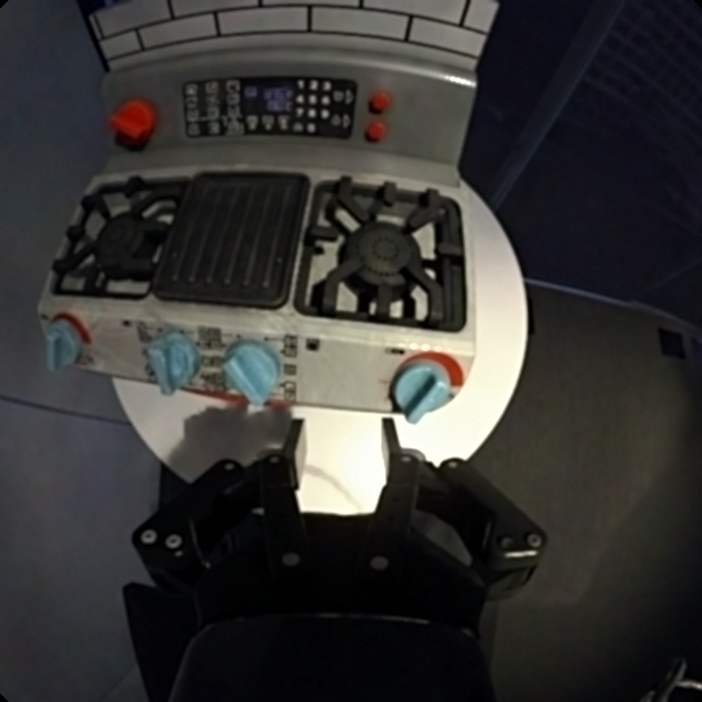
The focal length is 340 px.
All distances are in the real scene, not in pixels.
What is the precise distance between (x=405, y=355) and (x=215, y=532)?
0.521 feet

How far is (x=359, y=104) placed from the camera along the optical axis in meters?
0.231

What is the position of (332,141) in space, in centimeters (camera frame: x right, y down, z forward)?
(-1.6, -18.4, 25.8)

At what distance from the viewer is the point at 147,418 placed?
0.536 metres

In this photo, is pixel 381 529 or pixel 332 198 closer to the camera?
pixel 381 529

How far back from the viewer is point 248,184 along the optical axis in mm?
244

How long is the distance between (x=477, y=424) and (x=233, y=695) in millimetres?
609

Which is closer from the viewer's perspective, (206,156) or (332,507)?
(206,156)

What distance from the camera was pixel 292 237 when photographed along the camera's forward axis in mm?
228

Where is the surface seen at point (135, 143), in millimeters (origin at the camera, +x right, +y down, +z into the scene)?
(-209, -201, 236)

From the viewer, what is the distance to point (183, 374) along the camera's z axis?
0.222 m

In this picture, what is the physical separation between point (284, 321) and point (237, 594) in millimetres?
171

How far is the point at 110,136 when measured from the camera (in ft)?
0.768

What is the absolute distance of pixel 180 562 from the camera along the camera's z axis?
3.19 inches

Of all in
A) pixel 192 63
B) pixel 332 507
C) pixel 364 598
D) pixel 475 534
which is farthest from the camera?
pixel 332 507

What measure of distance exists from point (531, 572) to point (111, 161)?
44.6cm

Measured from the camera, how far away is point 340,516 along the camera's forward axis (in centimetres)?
10.8
